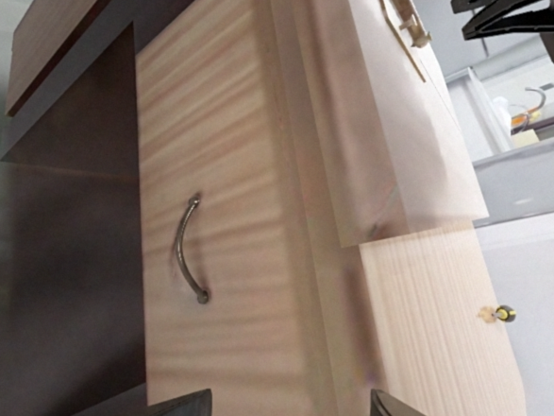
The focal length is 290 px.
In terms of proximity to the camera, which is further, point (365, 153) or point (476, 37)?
point (476, 37)

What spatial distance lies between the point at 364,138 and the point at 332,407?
0.401ft

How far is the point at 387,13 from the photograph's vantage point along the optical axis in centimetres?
15.9

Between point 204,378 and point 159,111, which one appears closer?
point 204,378

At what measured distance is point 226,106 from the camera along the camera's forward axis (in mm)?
203

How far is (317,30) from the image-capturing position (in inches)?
4.70

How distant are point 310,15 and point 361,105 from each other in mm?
54

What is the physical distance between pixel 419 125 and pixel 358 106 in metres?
0.082

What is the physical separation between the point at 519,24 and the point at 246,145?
212 mm

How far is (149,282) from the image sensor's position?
25.4 centimetres

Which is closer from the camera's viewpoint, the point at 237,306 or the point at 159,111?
the point at 237,306

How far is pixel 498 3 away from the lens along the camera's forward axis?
0.151 meters

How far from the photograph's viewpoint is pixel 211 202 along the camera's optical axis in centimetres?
20.8

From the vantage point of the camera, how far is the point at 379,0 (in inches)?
6.40

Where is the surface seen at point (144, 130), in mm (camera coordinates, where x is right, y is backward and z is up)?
(-110, -276, 75)

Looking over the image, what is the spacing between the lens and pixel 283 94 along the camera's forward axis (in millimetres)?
168

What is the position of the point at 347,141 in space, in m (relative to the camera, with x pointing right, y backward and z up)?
(0.030, -0.110, 0.029)
